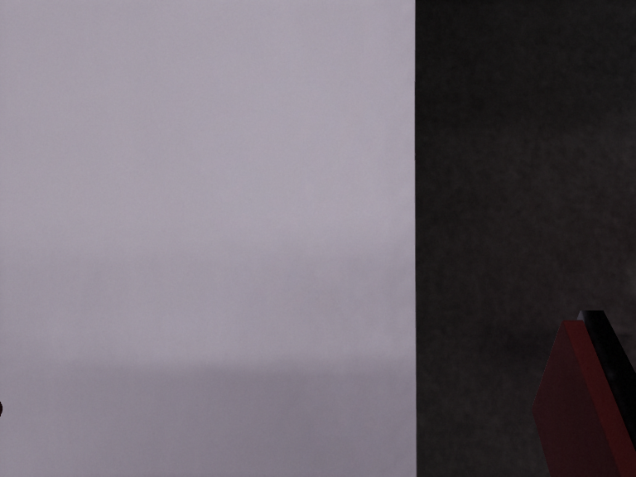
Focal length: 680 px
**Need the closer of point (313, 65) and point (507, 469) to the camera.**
Point (313, 65), I think.

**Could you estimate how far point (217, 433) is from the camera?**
Roughly 19.6 centimetres.

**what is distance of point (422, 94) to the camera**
About 87.2 centimetres from the camera.

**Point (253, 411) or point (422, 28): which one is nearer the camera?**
Point (253, 411) is closest.

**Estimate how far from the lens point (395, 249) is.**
I'd say 20.5 centimetres.

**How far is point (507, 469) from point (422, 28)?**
Around 56.1 centimetres, point to point.

